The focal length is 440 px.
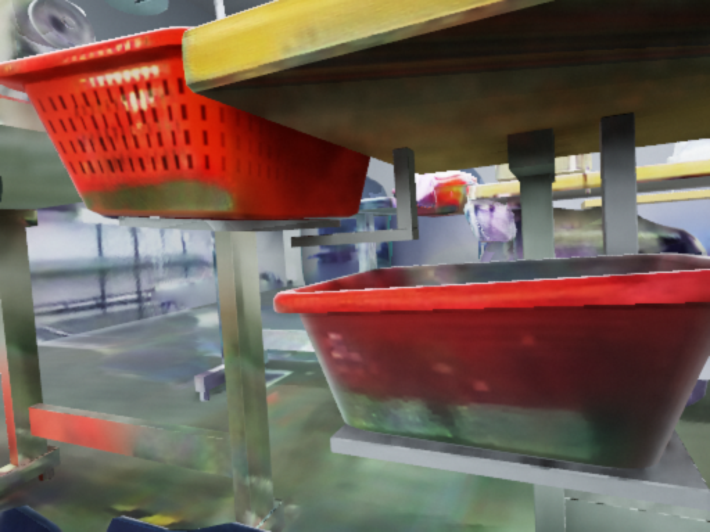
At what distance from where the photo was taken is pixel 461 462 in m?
0.317

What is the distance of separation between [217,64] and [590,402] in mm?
317

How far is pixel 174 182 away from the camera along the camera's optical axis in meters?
0.388

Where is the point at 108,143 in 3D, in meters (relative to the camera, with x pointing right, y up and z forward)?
(-0.225, 0.112, 0.407)

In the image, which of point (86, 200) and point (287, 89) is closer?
point (287, 89)

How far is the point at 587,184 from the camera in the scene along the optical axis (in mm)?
1184

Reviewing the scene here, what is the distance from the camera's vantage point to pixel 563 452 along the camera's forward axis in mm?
282

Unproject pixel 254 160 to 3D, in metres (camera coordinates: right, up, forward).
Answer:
(-0.093, 0.098, 0.409)

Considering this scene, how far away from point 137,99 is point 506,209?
117.3 cm

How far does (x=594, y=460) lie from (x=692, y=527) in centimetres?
49.6

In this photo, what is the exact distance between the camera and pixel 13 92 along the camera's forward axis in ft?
2.061

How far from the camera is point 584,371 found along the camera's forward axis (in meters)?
0.261

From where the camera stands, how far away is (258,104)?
13.56 inches

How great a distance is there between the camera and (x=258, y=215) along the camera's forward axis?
1.434 ft

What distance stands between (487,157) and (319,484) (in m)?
0.923

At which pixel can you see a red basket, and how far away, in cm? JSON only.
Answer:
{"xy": [534, 344], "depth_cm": 26.9}

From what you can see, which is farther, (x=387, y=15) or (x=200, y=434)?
(x=200, y=434)
